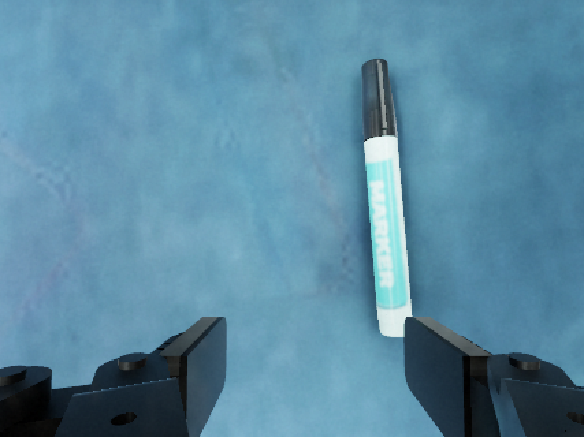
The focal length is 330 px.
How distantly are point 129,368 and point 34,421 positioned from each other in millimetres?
14

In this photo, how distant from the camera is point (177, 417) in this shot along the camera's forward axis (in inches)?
1.42

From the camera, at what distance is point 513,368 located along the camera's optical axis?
0.200 ft

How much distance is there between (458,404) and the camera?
7.1 centimetres

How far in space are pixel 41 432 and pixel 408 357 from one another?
0.091 meters

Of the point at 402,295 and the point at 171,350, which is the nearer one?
the point at 171,350

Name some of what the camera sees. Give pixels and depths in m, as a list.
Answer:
- teal marker (391,251): 0.166 m

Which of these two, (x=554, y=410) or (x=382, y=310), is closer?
(x=554, y=410)

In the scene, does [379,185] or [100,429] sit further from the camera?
[379,185]

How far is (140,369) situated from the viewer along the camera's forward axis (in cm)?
6.1

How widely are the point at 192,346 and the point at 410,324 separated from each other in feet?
0.208

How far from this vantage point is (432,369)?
8.4cm

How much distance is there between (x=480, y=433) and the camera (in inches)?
2.58

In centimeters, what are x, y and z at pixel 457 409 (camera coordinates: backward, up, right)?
(-7.2, -4.1, 3.6)

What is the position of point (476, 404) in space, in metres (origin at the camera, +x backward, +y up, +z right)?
(-0.067, -0.038, 0.037)

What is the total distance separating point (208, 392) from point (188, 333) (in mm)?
16

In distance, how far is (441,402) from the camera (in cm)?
8.0

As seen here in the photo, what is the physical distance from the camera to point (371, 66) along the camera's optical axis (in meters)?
0.172
